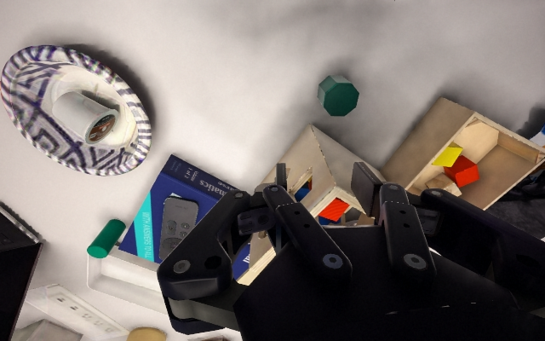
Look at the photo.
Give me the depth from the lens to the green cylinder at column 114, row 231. It's roughly 380 millimeters from the lens.
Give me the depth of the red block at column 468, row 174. It's roughly 325 millimeters from the lens.
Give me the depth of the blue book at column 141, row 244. It's roughly 366 millimeters from the lens.
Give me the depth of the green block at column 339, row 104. It's roughly 260 millimeters from the lens.
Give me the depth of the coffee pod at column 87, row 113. It's roughly 259 millimeters from the lens.
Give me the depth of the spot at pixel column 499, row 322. It's roughly 35 millimeters from the lens.
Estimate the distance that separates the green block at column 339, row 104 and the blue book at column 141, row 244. roughly 354 millimeters
